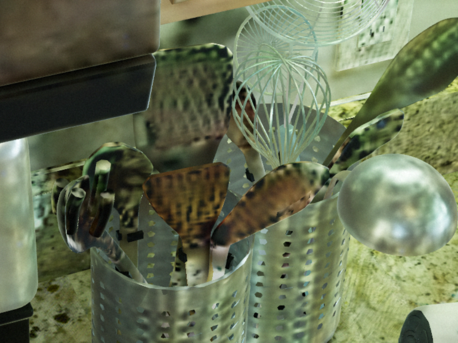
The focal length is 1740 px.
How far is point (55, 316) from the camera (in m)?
1.447
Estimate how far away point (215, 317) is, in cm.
144.6
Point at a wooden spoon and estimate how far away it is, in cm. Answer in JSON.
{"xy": [282, 203], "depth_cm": 125.0}
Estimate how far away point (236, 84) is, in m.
1.296
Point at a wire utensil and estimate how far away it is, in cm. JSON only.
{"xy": [369, 23], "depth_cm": 134.1}
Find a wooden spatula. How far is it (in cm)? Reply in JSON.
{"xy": [189, 199], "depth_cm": 125.2}
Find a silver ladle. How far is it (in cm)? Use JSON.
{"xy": [395, 184], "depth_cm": 121.8}
